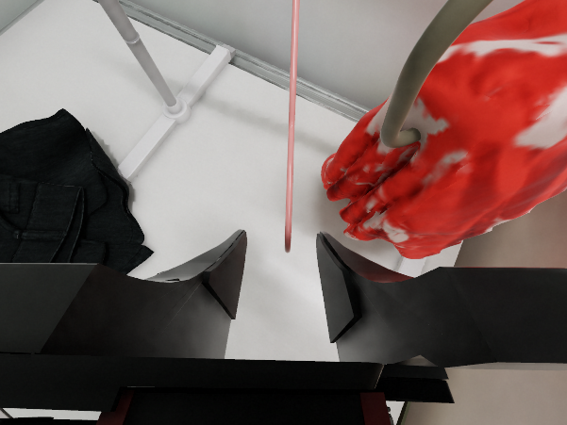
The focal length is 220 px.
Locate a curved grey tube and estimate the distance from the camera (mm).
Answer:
(434, 46), 53 mm

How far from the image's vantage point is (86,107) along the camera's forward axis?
467mm

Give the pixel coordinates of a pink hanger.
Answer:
(296,24)

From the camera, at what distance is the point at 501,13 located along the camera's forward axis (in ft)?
0.329

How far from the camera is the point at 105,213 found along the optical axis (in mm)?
398

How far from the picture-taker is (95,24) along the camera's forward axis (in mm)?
533

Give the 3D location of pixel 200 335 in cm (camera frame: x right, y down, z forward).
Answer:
(-2.8, 4.1, 7.5)

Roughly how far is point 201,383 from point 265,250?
362 mm

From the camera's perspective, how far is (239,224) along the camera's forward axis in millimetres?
395

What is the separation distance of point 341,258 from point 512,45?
0.103 m

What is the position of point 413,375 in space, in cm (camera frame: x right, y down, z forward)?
(3.7, 4.7, 6.4)

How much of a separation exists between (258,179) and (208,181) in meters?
0.097

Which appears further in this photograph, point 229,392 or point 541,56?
point 541,56

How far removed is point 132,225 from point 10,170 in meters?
0.205

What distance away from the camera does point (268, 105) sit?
18.29 inches

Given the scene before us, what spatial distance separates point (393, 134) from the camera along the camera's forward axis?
0.292 ft

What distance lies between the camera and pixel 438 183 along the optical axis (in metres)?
0.108

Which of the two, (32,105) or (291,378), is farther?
(32,105)
